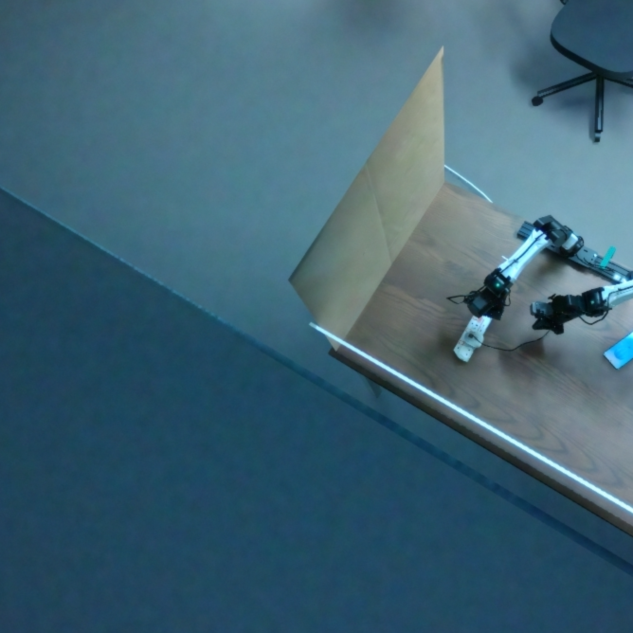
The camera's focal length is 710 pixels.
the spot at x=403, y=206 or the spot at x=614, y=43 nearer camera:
spot at x=403, y=206
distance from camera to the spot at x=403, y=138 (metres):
2.22
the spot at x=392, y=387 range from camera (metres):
2.64
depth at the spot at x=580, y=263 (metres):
2.61
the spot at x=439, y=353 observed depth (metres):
2.64
